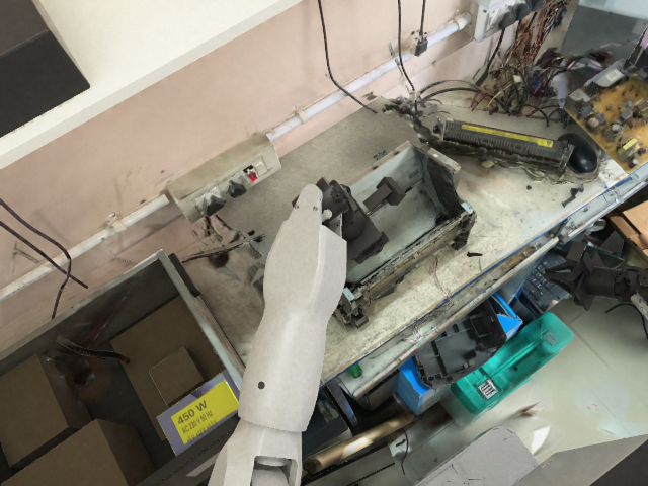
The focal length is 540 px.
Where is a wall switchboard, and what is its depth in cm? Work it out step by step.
Pixel: (194, 189)
Opposite edges: (179, 206), (275, 148)
Apparent size = √((275 − 179)² + (206 − 148)²) = 112 px
Physical size ≈ 22.7 cm
Depth = focal length × physical size ÷ apparent size = 540 × 22.7 ÷ 112 = 109.4 cm
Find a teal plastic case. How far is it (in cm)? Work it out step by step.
Pixel: (479, 395)
Opposite edges: (448, 414), (562, 322)
Apparent size = √((562 − 448)² + (414 − 322)²) = 146 px
Physical size ≈ 44.3 cm
Depth = focal length × physical size ÷ apparent size = 540 × 44.3 ÷ 146 = 163.8 cm
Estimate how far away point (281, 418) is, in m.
0.69
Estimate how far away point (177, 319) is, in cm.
108.6
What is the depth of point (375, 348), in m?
1.03
